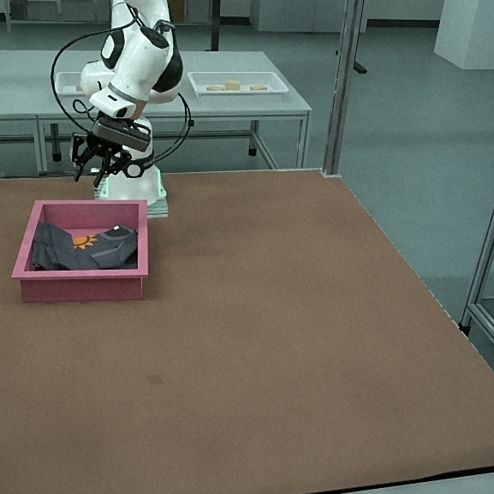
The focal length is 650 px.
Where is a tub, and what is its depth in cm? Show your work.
Pixel: (38, 291)
Edge pixels: (18, 251), (148, 250)
Apparent size = √((148 - 18)² + (251 - 250)²) = 130 px
Physical size ≈ 28.8 cm
Distance = focal length × physical size / apparent size = 650 × 28.8 / 130 = 144.0 cm
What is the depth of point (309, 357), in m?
1.32
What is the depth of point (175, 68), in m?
1.44
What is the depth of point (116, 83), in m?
1.33
